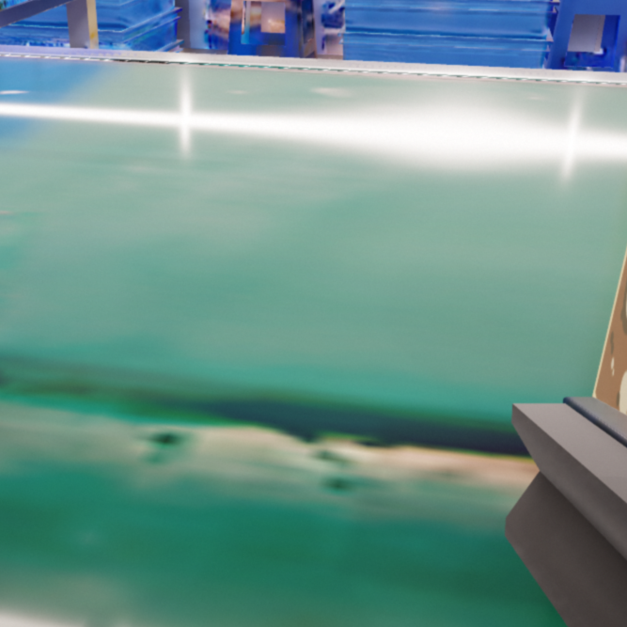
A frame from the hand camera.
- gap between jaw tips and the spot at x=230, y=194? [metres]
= 0.338
